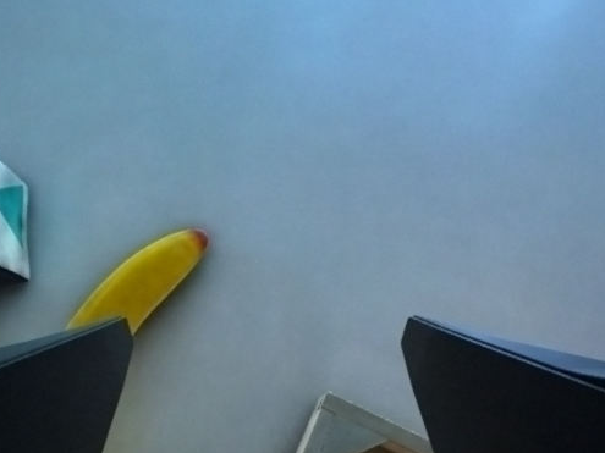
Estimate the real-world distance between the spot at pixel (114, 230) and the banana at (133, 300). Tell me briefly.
Roughly 7.7 cm in a straight line.
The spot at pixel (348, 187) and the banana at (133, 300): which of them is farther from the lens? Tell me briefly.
The spot at pixel (348, 187).
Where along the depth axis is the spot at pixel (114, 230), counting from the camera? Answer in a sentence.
It's 32.9 cm away.
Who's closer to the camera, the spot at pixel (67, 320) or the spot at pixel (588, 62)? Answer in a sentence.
It's the spot at pixel (67, 320).
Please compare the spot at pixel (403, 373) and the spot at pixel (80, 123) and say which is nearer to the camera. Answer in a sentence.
The spot at pixel (403, 373) is closest.
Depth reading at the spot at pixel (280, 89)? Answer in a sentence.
It's 38.9 cm away.
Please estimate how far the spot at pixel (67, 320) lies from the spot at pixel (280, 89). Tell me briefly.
About 23.6 cm.
